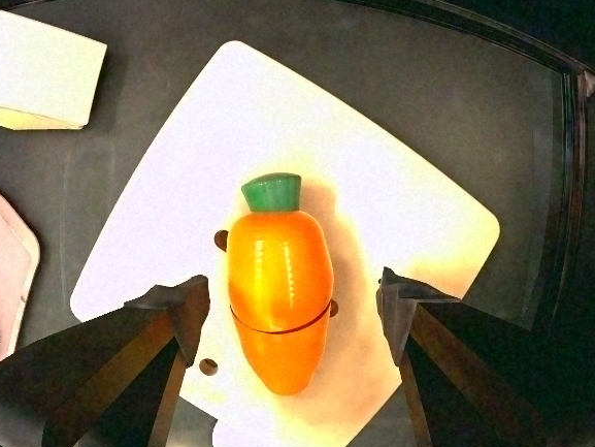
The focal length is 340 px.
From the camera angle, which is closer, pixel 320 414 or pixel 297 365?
pixel 297 365

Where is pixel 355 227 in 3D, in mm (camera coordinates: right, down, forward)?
(23, 2, 134)

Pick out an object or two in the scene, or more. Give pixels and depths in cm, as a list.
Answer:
- knife block (17, 65): 15.9 cm
- orange carrot (284, 290): 9.9 cm

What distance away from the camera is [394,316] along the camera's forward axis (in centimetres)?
9.0

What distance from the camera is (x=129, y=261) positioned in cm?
13.4

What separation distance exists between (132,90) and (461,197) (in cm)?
25.3

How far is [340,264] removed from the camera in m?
0.134

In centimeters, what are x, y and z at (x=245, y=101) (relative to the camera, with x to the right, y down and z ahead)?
(-2.1, -5.0, 13.2)

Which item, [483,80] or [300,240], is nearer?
[300,240]

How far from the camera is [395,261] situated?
0.135 meters

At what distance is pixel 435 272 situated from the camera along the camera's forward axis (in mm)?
135

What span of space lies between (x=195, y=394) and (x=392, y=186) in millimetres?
127

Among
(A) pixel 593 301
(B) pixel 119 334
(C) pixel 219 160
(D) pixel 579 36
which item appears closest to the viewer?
(B) pixel 119 334

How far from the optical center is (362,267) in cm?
13.5

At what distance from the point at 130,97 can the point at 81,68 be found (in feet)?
0.162

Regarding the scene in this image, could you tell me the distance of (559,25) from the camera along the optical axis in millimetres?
201

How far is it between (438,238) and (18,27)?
29.6cm

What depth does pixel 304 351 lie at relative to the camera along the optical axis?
0.345ft
